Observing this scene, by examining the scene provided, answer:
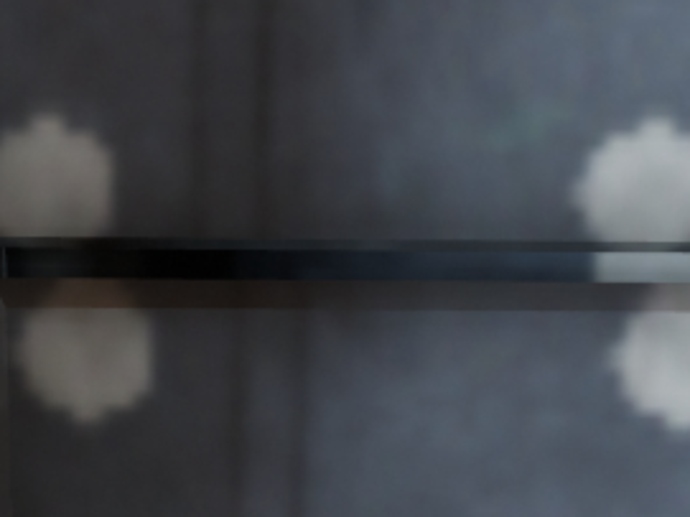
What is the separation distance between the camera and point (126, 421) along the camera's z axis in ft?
0.35

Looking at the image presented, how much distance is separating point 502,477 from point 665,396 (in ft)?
0.04

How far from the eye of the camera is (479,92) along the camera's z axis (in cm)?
10.4

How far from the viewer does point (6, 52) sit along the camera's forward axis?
10.1 centimetres

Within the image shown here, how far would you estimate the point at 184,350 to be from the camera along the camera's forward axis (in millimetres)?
104

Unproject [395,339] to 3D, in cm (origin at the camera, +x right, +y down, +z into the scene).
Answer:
(0.3, 0.5, 10.5)

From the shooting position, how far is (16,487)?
0.11 metres

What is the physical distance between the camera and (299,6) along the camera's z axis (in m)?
0.10

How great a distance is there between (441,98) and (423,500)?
25mm

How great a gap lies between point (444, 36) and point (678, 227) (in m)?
0.02

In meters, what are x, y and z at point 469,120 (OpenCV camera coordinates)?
(0.007, -0.008, 0.104)

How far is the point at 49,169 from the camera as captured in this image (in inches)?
4.06

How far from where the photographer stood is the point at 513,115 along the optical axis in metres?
0.10

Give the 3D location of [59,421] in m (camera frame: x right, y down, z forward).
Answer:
(-0.017, 0.010, 0.105)

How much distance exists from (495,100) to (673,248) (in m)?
0.01

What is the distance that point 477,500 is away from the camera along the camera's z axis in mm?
109
